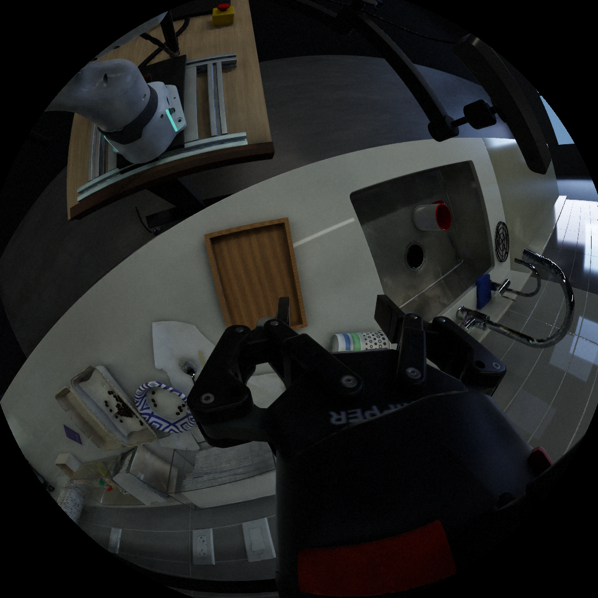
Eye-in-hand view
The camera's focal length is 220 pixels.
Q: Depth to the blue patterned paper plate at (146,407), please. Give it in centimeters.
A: 38.2cm
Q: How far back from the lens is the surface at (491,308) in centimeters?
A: 56.6cm
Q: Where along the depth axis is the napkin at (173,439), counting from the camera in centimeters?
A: 43.1cm
